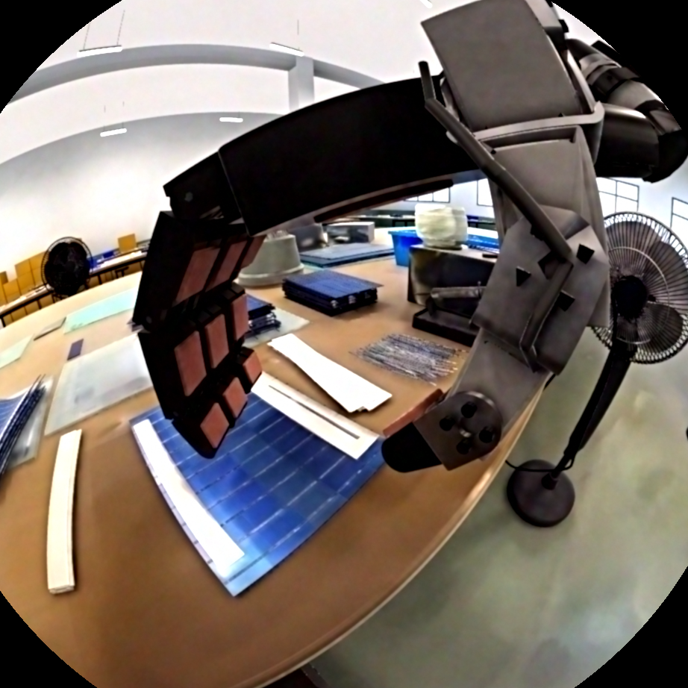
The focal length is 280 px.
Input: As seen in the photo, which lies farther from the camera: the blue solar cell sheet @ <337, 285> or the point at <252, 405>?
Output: the blue solar cell sheet @ <337, 285>
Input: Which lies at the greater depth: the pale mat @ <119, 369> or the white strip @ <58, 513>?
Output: the pale mat
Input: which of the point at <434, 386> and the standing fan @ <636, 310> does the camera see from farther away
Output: the standing fan @ <636, 310>
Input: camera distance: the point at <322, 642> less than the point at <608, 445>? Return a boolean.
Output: true
